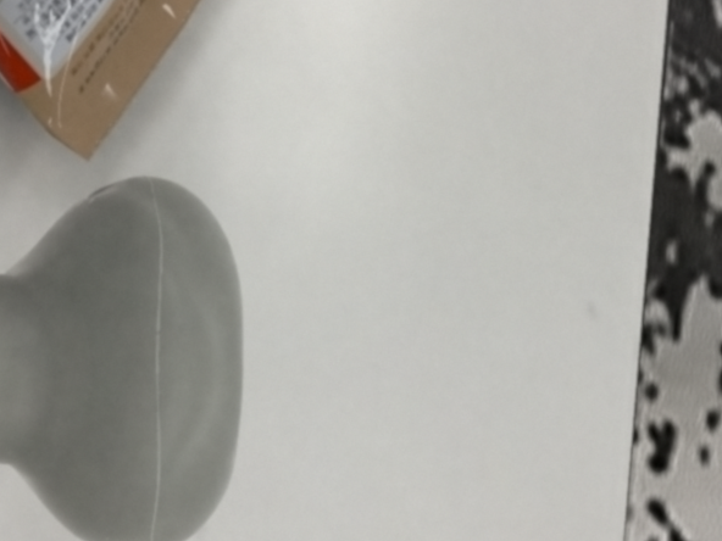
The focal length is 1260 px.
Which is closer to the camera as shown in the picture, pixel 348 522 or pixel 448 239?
pixel 348 522

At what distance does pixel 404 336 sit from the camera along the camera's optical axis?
1.504 feet

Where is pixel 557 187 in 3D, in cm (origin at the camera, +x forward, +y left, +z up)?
(52.0, -8.1, 3.5)

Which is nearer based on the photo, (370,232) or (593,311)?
(370,232)

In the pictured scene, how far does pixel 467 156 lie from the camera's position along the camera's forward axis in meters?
0.486

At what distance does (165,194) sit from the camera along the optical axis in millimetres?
204

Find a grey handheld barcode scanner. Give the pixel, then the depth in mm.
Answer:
[126,288], 184 mm

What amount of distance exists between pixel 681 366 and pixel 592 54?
1.368 m

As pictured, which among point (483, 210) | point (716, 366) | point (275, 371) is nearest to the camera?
point (275, 371)

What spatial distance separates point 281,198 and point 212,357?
245mm

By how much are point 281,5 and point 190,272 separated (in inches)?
10.21

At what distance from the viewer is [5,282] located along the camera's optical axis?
19.6 cm

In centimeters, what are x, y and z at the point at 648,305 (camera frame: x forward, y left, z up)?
(179.4, -40.9, -4.9)

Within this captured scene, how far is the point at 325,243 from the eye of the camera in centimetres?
43.7

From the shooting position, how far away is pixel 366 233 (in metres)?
0.449

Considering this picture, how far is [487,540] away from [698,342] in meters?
1.459

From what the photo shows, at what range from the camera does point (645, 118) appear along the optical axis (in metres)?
0.562

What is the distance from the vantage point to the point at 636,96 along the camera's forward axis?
1.832ft
